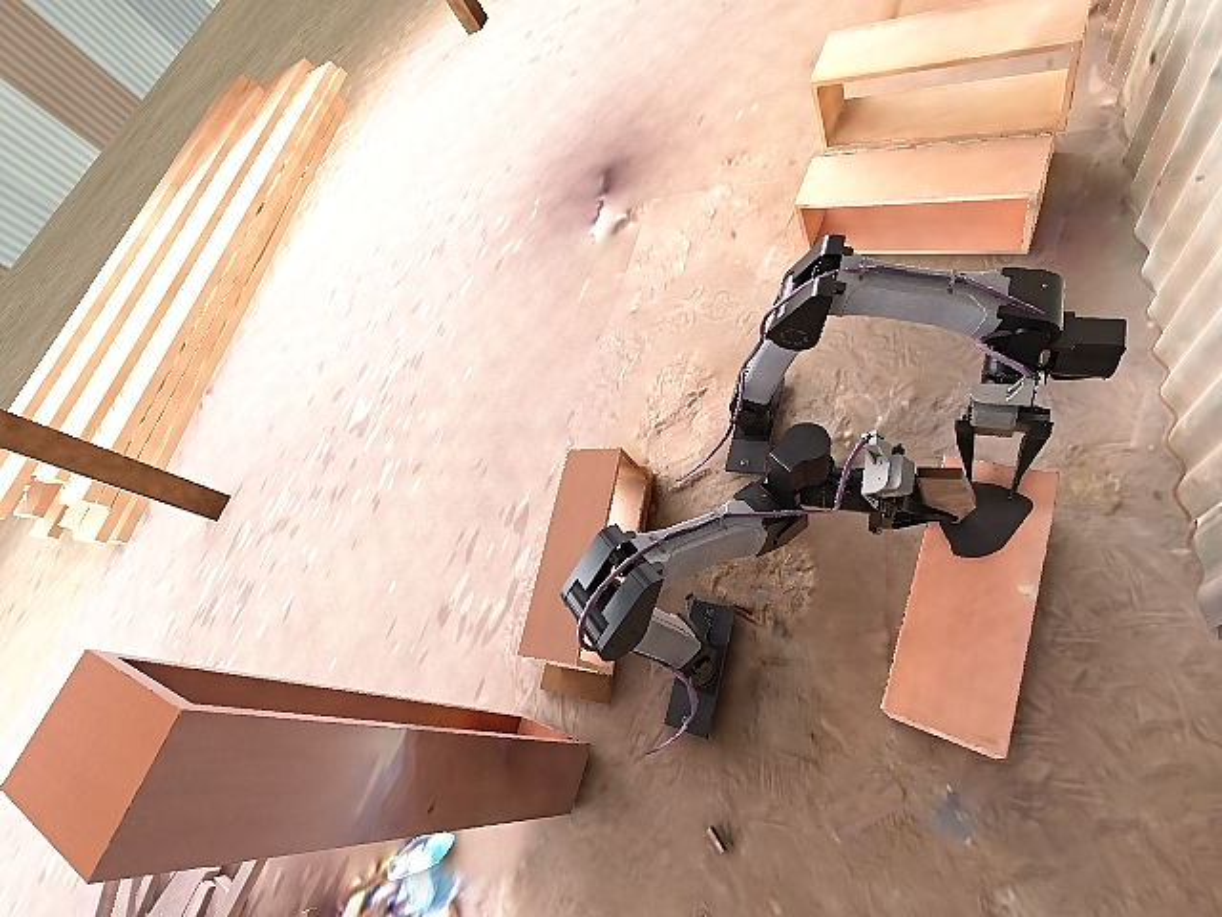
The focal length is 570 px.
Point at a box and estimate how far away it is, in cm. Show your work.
Location: (959, 193)
Opposite edges: (921, 147), (932, 253)
Span in the image = √((932 - 921)² + (253 - 147)²) = 107 px
True span ≈ 18.9 cm
Depth = focal length × true span / span in the image = 570 × 18.9 / 107 = 100.7 cm
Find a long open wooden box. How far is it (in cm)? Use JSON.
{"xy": [153, 780], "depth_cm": 39.1}
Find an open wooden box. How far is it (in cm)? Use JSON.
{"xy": [1047, 27], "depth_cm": 85.0}
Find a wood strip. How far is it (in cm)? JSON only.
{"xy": [948, 491], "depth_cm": 66.1}
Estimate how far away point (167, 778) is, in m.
0.399
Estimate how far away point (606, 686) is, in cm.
99.6
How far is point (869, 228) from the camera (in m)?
1.178
